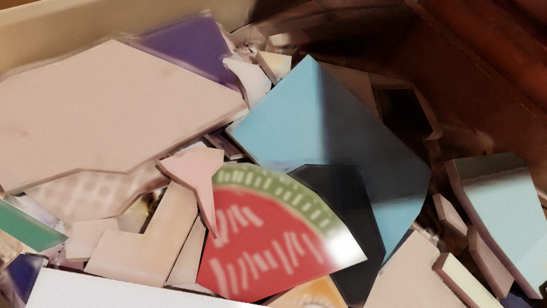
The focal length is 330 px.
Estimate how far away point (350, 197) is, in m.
0.159
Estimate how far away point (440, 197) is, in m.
0.173
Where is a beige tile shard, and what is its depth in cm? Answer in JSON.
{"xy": [141, 262], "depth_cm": 13.4}
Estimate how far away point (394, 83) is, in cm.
22.3
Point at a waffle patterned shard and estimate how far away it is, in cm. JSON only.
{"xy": [115, 200], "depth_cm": 14.6}
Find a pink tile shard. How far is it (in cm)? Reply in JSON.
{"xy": [199, 159], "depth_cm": 14.9}
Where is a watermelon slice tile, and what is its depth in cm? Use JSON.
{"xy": [263, 207], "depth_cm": 15.2}
